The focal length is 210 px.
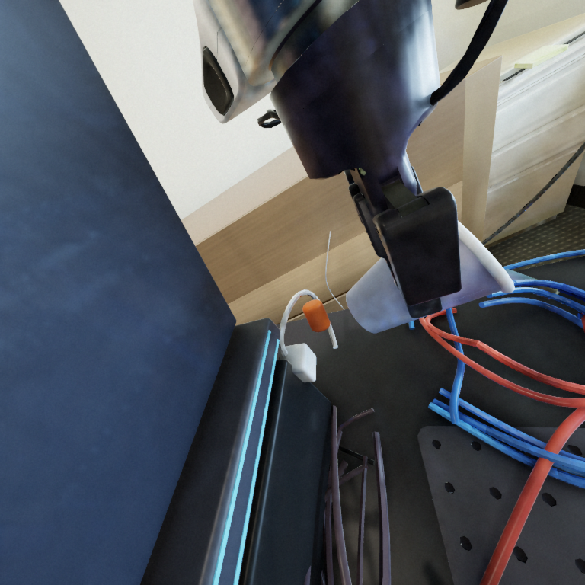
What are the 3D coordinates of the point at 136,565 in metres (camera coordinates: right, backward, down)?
(-0.066, -0.088, 0.116)

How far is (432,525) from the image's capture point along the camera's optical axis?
14.7 cm

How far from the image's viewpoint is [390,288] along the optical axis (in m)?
0.17

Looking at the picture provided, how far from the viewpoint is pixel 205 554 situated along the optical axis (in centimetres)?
9.0

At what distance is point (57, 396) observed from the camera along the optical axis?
65 millimetres

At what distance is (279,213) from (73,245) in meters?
0.64

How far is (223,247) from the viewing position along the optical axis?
2.321ft

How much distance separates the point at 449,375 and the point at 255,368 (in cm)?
18.8

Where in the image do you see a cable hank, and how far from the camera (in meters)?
[532, 451], 0.133 meters

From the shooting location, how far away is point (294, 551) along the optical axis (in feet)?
0.41

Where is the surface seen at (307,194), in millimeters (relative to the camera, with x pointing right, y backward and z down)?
(46, -639, -303)

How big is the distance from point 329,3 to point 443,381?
26.2 cm

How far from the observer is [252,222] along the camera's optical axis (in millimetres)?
669

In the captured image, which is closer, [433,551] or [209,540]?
[209,540]

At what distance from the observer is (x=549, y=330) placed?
0.19m

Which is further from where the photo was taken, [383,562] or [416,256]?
[383,562]

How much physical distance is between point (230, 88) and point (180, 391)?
17.3 centimetres

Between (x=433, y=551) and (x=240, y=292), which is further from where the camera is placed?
(x=240, y=292)
